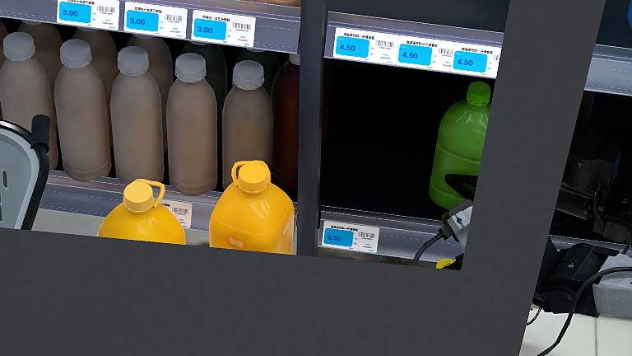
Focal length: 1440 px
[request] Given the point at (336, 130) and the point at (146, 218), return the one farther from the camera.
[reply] I think the point at (336, 130).
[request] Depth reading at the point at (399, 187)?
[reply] About 2.15 m.
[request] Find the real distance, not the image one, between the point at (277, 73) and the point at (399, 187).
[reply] Roughly 0.28 m in a straight line.
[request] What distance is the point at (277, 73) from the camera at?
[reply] I'd say 2.00 m.
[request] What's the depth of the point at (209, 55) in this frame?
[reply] I'd estimate 2.02 m.
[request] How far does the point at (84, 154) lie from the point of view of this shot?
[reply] Maybe 2.07 m.
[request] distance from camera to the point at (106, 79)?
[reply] 2.07 m, roughly.
